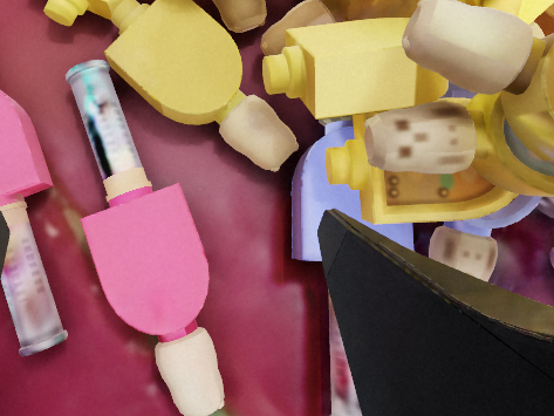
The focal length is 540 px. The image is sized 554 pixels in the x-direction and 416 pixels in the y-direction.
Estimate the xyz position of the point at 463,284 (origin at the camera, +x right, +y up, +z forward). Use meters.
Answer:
(0.029, -0.012, 0.100)

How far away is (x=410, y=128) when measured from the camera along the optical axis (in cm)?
20.8

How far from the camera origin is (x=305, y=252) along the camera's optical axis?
0.840 ft

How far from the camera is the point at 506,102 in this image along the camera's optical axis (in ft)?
0.671

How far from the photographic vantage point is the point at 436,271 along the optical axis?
105 millimetres

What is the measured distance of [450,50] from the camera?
184 millimetres

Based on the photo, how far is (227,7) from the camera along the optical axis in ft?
0.863

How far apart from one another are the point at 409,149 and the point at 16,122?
17.4 centimetres

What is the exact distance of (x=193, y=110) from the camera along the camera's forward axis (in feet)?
0.825

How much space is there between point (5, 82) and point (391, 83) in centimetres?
19.5

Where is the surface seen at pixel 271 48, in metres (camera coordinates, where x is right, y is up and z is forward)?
(-0.003, 0.078, 0.260)

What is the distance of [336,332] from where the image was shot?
264 mm

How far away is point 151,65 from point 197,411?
0.522ft

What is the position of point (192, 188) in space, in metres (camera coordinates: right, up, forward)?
(-0.044, 0.011, 0.276)

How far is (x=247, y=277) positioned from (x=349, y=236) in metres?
0.152

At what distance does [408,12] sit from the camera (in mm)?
272
